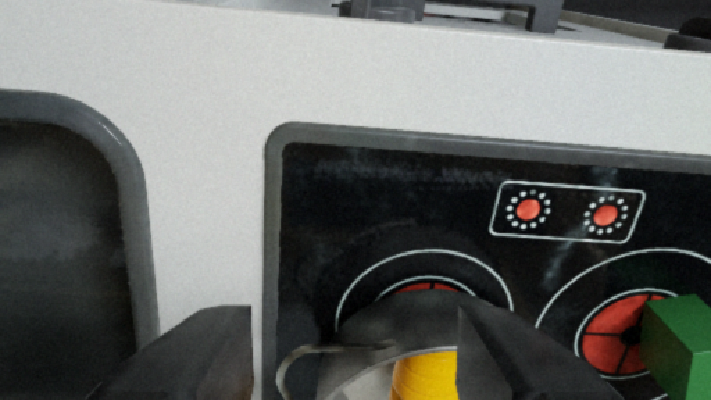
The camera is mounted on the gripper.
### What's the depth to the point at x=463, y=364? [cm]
11.2 cm

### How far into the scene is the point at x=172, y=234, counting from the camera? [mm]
226 mm

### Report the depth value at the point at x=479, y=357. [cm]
9.7 cm

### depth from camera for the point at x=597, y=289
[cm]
24.3 cm

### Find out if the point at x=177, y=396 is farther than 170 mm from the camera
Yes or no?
no

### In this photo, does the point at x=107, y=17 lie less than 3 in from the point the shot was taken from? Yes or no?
no

